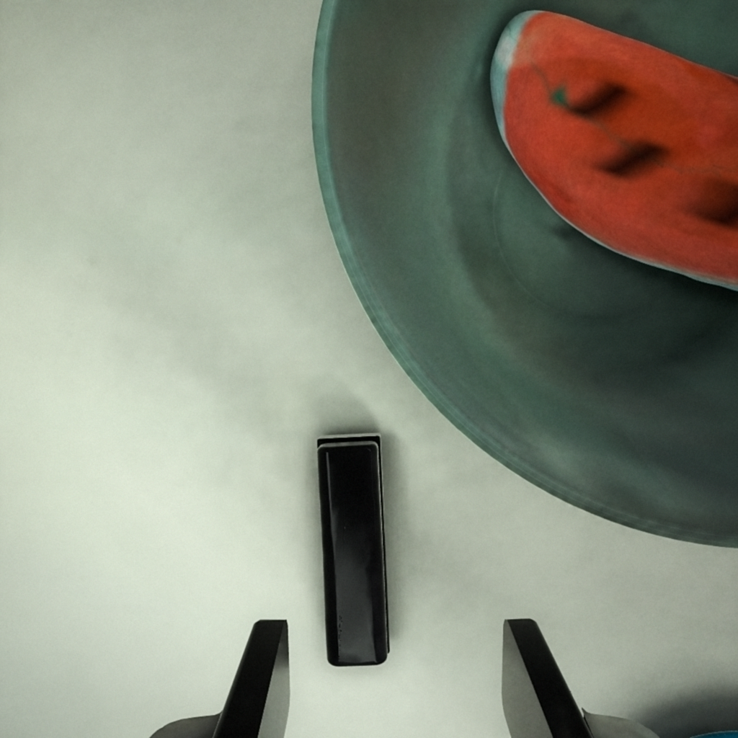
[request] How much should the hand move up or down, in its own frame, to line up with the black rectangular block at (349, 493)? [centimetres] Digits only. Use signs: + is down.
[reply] -1.8
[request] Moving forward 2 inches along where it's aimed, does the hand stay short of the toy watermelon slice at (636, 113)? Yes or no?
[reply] no
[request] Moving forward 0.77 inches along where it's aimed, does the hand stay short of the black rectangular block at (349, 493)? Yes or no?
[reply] yes
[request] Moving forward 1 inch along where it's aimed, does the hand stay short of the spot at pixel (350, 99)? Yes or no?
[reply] no
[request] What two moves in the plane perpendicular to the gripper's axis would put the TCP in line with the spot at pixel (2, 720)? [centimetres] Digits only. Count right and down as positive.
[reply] (-12.7, 6.5)
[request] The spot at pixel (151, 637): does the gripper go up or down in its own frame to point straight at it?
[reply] down
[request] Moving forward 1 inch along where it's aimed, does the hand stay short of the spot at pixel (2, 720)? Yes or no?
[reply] yes
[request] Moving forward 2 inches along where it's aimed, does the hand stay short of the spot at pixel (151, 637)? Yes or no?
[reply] yes
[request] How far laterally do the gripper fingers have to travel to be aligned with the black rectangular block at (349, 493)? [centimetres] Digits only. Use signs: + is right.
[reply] -1.1
